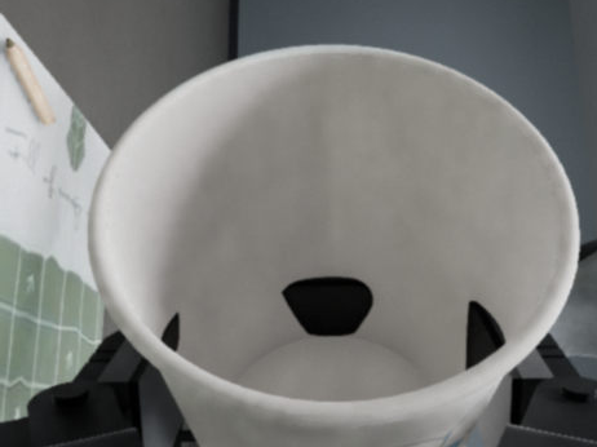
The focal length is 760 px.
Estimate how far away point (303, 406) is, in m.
0.088
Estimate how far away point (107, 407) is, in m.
0.108
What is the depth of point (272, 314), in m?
0.178
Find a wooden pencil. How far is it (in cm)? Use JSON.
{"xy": [14, 57], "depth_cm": 54.7}
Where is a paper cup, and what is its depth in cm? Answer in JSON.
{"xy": [287, 189], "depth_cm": 15.9}
